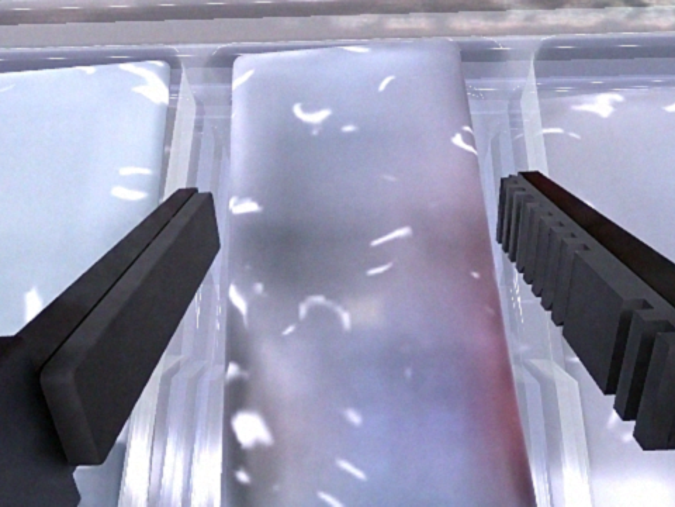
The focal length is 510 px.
Tell me the depth offset from point (499,457) to the silvery rectangular pack near (366,171). Answer in cm.
Answer: 2.1 cm.
What's the spatial distance between point (466,338) and the silvery rectangular pack near (366,171)? Answer in cm.
Answer: 4.3 cm.
What's the camera's distance to point (435,334)? Answer in cm.
Answer: 10.3 cm.
From point (393,403), how far is point (71,228)? Answer in cm.
Answer: 8.0 cm.
Guess how far point (439,206) is from the lens. Answer in cm.
Answer: 11.2 cm.
What distance is point (393,403) from the camera at? Answer in cm.
Answer: 9.9 cm.
Depth of point (71,228) from the viewer? Answer in cm.
Answer: 11.5 cm.
What's the 3D distance point (499,457) to point (439,206)? Answer in cm.
Answer: 5.1 cm.
